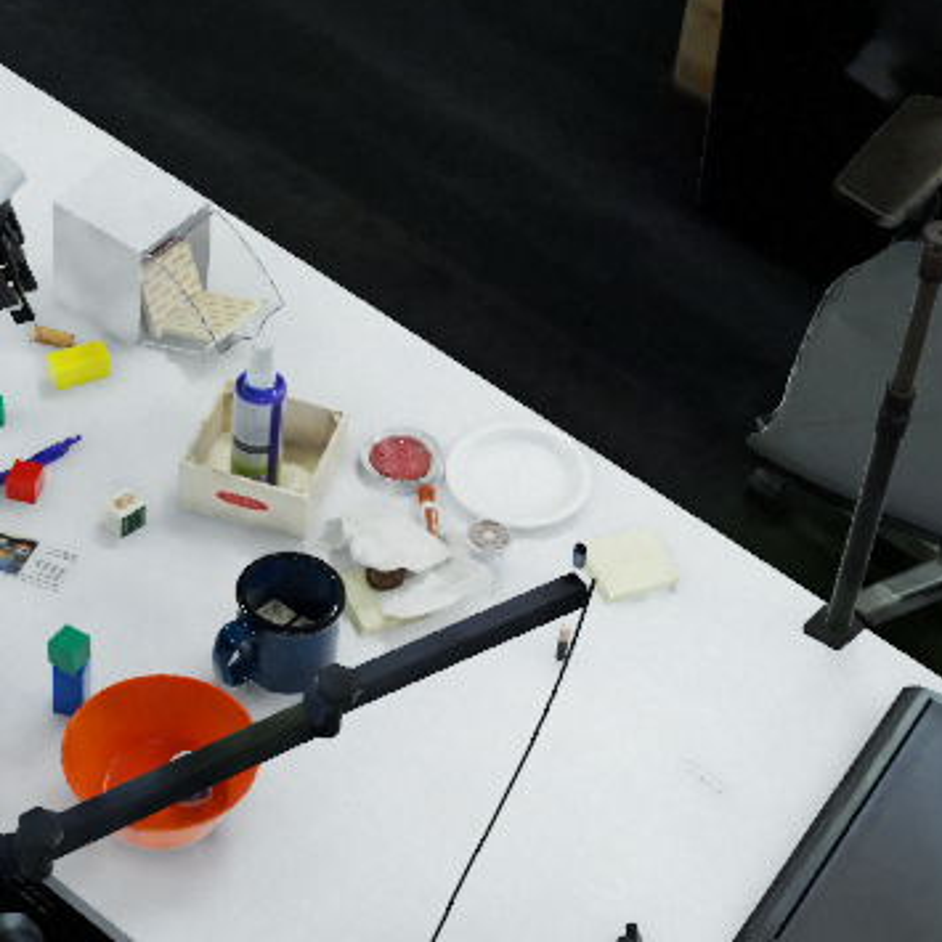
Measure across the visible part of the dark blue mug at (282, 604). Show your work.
Real span: about 13.2 cm
Edges: (269, 692), (290, 552)
Apparent span = sqrt((290 - 269)^2 + (692 - 552)^2) = 142 px
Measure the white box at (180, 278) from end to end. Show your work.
Real span: about 25.1 cm
Edges: (53, 203), (262, 326)
Apparent span = sqrt((262 - 53)^2 + (326 - 203)^2) = 243 px
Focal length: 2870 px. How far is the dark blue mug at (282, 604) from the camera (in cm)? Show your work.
Depth = focal length * real span / apparent span = 2870 * 13.2 / 142 = 266.8 cm
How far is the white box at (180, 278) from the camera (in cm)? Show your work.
Depth = focal length * real span / apparent span = 2870 * 25.1 / 243 = 296.4 cm
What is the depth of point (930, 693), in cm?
278.7
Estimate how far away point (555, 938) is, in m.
2.54
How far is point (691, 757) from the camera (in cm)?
272.2
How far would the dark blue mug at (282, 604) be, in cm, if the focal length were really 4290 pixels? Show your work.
Depth = focal length * real span / apparent span = 4290 * 13.2 / 142 = 398.8 cm
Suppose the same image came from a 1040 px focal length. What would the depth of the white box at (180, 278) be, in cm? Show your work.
Depth = focal length * real span / apparent span = 1040 * 25.1 / 243 = 107.4 cm
